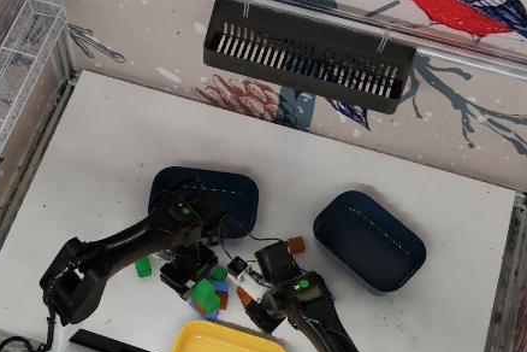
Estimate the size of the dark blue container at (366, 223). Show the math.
Physical span ≈ 25.0 cm
Opposite edges: (326, 206), (410, 279)
Span in the image = √((410 − 326)² + (279 − 206)²) = 111 px
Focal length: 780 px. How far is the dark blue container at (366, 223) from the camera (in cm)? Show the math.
Distance from the camera = focal length × physical span / span in the image = 780 × 25.0 / 111 = 175.7 cm
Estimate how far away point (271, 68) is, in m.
1.537
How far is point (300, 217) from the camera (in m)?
1.823
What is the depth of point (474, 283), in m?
1.766
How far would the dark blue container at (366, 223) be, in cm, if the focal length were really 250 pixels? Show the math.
Distance from the camera = focal length × physical span / span in the image = 250 × 25.0 / 111 = 56.3 cm
